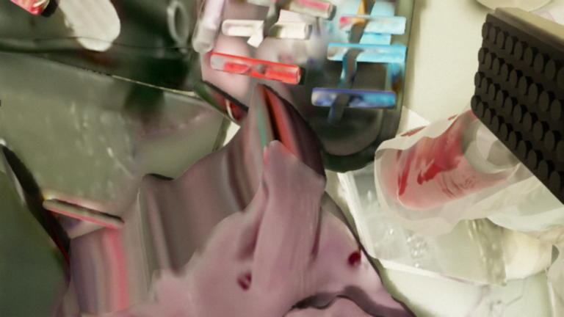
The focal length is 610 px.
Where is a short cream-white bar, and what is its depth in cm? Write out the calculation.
Position in the image: (291, 28)
Edge pixels: (269, 28), (308, 30)
Span in pixels = sqrt((308 - 269)^2 + (30 - 28)^2) = 39 px
True span ≈ 2.5 cm
Distance from the camera = focal length * true span / span in pixels = 610 * 2.5 / 39 = 39.1 cm
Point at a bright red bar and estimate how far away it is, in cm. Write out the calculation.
Position in the image: (227, 64)
Edge pixels: (210, 60), (300, 75)
Span in pixels = sqrt((300 - 210)^2 + (75 - 60)^2) = 91 px
True span ≈ 6.1 cm
Distance from the camera = focal length * true span / span in pixels = 610 * 6.1 / 91 = 40.9 cm
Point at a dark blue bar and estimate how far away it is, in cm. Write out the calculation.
Position in the image: (324, 97)
Edge pixels: (311, 96), (394, 100)
Span in pixels = sqrt((394 - 311)^2 + (100 - 96)^2) = 83 px
True span ≈ 5.0 cm
Distance from the camera = focal length * true span / span in pixels = 610 * 5.0 / 83 = 36.7 cm
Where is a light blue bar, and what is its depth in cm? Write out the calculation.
Position in the image: (378, 49)
Edge pixels: (327, 51), (405, 54)
Span in pixels = sqrt((405 - 327)^2 + (54 - 51)^2) = 78 px
True span ≈ 4.7 cm
Distance from the camera = focal length * true span / span in pixels = 610 * 4.7 / 78 = 36.8 cm
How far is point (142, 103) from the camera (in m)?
0.41
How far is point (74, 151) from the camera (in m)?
0.40
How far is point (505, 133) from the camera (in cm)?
10.5
